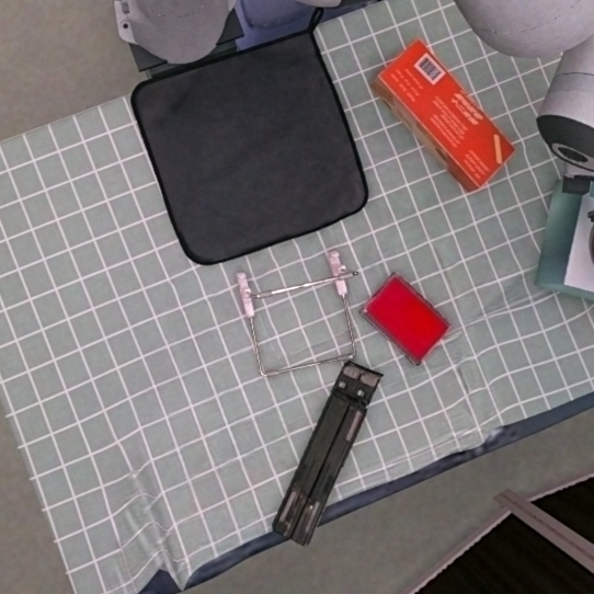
Measured from the camera, the spot at [272, 123] is 1.04 m away.
The wire rack stand at [248, 307] has a depth from the camera of 1.04 m.
Along the camera's viewing axis, the orange carton box at [476, 135] is 1.04 m out.
